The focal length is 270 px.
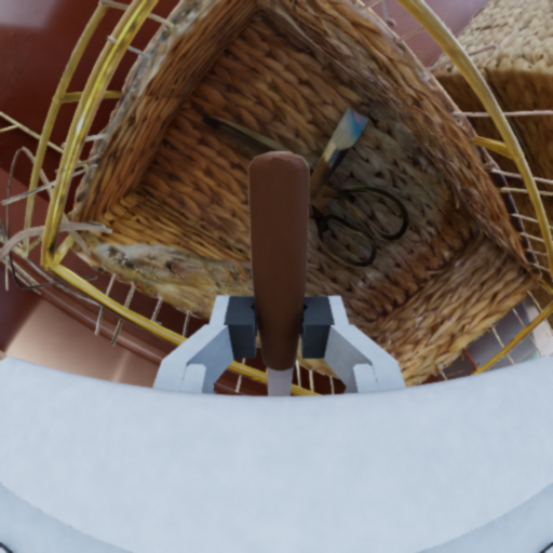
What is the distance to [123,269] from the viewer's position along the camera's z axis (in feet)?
0.619

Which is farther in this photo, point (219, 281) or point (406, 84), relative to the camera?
point (219, 281)

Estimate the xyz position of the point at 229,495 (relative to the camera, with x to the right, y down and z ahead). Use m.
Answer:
(-0.008, 0.039, 0.036)

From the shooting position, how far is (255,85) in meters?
0.215

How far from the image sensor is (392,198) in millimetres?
264

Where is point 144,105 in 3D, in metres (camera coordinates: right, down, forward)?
(-0.093, -0.120, 0.146)

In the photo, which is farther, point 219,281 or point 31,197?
point 219,281

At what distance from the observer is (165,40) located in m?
0.106

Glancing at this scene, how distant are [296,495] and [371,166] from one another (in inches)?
11.61

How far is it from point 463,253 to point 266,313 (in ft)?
1.159

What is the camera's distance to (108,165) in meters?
0.159

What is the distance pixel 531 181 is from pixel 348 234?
22.1 centimetres

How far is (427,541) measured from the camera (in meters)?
0.025

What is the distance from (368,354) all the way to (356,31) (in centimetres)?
18.2

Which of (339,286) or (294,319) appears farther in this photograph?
(339,286)

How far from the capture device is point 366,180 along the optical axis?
10.79 inches

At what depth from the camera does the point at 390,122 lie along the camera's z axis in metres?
0.234
